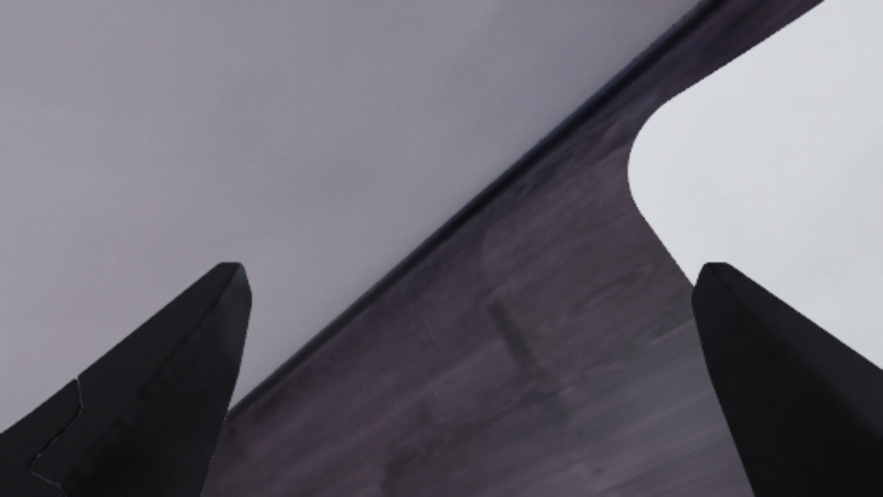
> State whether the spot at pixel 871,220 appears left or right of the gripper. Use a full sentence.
With the gripper as reference, the spot at pixel 871,220 sits to the right.
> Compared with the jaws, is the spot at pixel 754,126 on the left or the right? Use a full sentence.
To reach the spot at pixel 754,126, the hand has to go right.
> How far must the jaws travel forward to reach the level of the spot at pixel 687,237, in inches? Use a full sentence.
Looking down the gripper's axis, the fingertips are behind the spot at pixel 687,237 by 7.7 in.
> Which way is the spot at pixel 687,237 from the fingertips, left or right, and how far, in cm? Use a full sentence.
Seen from the wrist camera, the spot at pixel 687,237 is offset from the fingertips by 14.3 cm to the right.
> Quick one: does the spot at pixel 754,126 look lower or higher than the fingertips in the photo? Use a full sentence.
In the photo, the spot at pixel 754,126 appears higher than the fingertips.
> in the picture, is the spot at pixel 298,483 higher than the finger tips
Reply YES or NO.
NO.
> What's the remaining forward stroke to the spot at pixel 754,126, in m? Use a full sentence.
The spot at pixel 754,126 lies ahead of the gripper tips, along the gripper axis, by 0.217 m.
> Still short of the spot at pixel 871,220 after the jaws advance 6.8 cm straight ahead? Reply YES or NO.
YES
